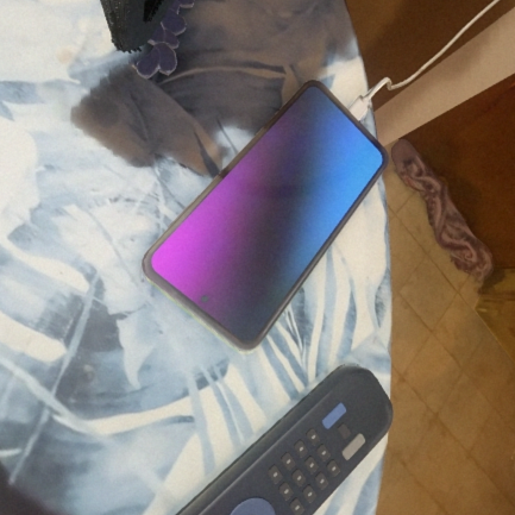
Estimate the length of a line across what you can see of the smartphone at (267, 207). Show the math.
Real size ≈ 7.7 cm
Endpoints: (222, 169), (323, 256)
Apparent size = √((323 - 222)² + (256 - 169)²) = 133 px
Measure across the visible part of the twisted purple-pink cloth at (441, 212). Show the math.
Real size ≈ 63.4 cm
Endpoints: (394, 143), (486, 278)
Apparent size = √((486 - 394)² + (278 - 143)²) = 163 px
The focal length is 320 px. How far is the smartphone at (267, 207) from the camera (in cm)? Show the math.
Distance = focal length · real size / apparent size = 320 · 7.7 / 133 = 18.5 cm
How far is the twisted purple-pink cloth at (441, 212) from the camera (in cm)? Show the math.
Distance = focal length · real size / apparent size = 320 · 63.4 / 163 = 124.5 cm
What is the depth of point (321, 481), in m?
0.165
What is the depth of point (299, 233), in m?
0.189
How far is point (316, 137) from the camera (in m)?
0.202
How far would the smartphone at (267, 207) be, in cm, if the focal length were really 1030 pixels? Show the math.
Distance = focal length · real size / apparent size = 1030 · 7.7 / 133 = 59.6 cm
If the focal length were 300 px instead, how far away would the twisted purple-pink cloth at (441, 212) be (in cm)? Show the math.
Distance = focal length · real size / apparent size = 300 · 63.4 / 163 = 116.7 cm
